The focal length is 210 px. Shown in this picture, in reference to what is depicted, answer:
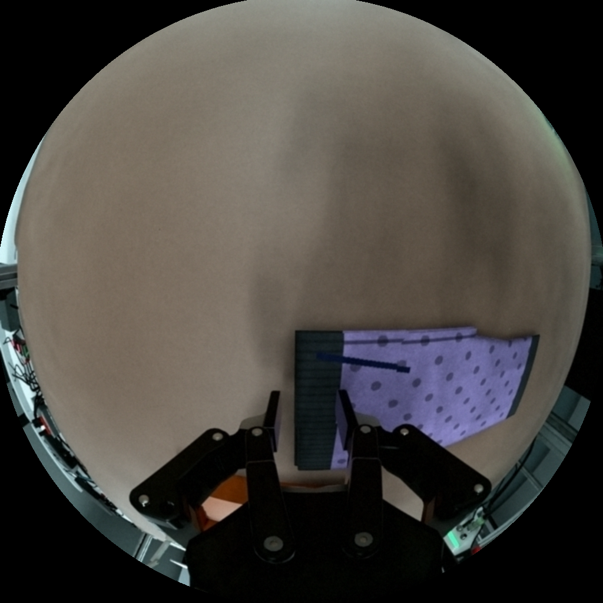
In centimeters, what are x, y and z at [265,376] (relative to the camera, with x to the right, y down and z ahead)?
(-2.7, 5.6, 15.0)

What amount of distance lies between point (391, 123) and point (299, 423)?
0.822ft

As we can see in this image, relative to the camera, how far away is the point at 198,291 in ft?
0.454

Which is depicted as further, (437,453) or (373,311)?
(373,311)

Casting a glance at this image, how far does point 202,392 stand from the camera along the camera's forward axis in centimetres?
15.4

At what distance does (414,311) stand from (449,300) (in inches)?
1.37

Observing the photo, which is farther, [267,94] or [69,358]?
[69,358]

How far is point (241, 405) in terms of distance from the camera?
0.156m

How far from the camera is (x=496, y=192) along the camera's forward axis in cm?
12.1

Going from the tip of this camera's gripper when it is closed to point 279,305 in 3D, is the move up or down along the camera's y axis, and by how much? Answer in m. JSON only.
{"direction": "up", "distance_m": 0.065}

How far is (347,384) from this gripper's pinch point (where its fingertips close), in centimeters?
3.0

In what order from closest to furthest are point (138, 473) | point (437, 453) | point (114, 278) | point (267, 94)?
point (437, 453) < point (267, 94) < point (114, 278) < point (138, 473)

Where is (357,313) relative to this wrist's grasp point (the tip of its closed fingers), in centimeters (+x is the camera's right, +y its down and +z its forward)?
(3.4, -6.0, 0.9)

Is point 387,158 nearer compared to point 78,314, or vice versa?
point 387,158

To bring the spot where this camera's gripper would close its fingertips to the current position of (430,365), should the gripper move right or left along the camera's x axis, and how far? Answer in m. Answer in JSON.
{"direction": "right", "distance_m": 0.097}

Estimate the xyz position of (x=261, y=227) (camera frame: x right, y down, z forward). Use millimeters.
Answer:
(-26, -49, 131)

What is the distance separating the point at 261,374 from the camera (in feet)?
0.492

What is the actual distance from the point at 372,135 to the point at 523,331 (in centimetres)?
26.2

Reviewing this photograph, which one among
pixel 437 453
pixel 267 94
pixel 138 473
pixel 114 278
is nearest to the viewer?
pixel 437 453

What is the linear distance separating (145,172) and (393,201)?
0.200 metres

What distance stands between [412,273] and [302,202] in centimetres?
9.1

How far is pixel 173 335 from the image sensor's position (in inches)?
5.70

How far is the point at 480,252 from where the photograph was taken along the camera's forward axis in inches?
5.22

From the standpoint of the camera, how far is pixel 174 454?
0.568 feet

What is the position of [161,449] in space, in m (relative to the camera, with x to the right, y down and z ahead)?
(-0.172, 0.180, 0.172)

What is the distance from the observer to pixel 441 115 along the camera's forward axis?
0.358 ft

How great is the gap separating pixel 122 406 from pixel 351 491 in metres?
0.260
